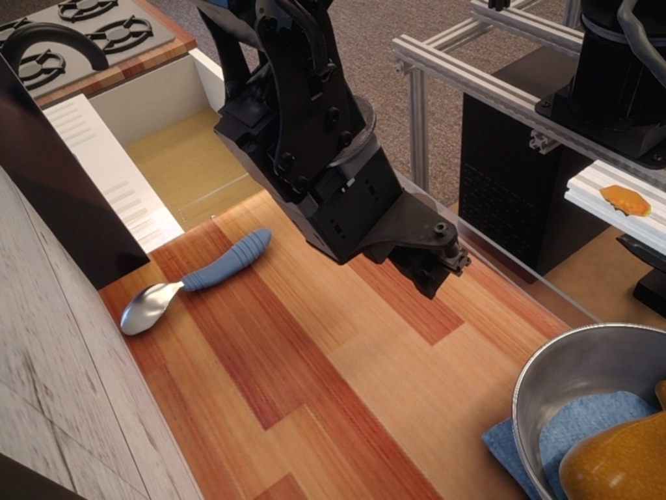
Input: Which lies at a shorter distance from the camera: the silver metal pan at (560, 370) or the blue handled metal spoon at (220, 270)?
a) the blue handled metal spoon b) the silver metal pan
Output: b)
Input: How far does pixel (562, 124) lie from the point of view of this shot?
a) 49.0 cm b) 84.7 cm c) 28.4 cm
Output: a)
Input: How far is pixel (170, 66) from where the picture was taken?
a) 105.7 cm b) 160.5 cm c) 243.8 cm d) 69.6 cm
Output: d)
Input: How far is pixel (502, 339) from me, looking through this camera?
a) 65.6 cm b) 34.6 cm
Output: b)
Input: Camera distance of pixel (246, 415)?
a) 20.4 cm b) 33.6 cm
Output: b)
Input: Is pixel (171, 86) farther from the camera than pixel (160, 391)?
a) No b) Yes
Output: b)
